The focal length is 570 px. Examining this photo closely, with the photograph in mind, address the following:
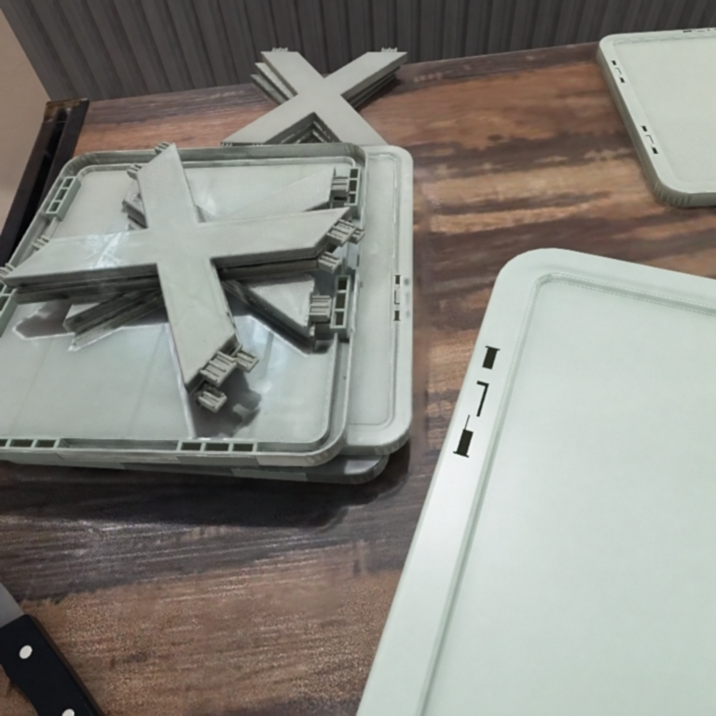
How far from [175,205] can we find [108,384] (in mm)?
119

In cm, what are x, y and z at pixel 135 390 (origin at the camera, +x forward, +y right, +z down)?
(33.3, -13.0, 1.9)

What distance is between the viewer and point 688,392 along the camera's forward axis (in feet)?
0.545

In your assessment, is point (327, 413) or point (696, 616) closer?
point (696, 616)

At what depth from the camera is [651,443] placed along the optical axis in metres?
0.158

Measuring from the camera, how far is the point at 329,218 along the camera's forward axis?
342mm

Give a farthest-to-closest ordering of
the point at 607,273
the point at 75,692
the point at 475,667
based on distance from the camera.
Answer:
the point at 75,692
the point at 607,273
the point at 475,667

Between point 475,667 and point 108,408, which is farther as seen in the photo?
point 108,408

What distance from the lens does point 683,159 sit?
1.523 ft

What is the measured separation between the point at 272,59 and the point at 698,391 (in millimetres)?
538

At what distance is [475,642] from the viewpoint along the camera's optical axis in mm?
133

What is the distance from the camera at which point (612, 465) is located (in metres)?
0.155

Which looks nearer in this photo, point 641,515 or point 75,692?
point 641,515

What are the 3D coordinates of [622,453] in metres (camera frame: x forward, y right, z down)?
(0.157, 0.073, 0.026)

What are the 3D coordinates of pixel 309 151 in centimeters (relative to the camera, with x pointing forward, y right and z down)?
(44.7, -3.8, -16.2)

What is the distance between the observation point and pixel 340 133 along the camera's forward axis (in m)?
0.490

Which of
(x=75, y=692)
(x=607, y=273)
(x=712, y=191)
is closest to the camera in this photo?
(x=607, y=273)

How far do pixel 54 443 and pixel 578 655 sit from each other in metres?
0.282

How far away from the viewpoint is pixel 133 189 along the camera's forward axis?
41.2 centimetres

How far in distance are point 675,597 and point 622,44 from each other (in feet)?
1.966

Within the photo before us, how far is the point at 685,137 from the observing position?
0.480 metres

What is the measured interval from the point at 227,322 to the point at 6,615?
0.644ft

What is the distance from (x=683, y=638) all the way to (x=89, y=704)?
26.9cm
